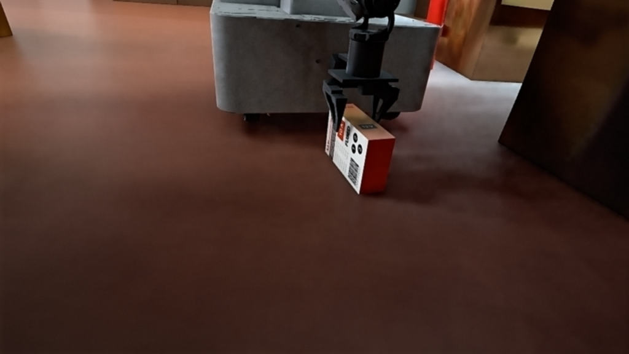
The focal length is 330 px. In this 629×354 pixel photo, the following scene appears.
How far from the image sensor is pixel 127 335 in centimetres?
32.8

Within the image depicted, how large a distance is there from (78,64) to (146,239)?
1.028 meters

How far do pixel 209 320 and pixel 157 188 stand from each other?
0.923 feet

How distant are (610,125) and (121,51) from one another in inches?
62.55

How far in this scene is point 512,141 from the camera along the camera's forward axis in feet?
2.584

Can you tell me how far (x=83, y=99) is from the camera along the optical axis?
0.864 metres

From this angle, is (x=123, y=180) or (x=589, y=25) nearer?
(x=123, y=180)

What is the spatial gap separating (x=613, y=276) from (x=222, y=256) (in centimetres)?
52.9

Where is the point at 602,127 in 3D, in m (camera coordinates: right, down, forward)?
(0.522, -0.090, 0.599)

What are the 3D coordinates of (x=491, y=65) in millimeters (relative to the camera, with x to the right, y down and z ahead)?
(735, -462, 1372)

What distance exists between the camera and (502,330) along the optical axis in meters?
0.366

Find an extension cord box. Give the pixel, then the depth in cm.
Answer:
(370, 141), 52.8 cm

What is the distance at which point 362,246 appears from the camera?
0.465 meters

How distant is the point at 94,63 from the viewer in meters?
1.171

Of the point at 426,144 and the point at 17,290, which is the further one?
the point at 426,144

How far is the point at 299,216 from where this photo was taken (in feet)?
1.684

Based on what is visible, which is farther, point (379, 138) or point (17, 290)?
point (379, 138)

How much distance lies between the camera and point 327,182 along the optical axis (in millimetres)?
606
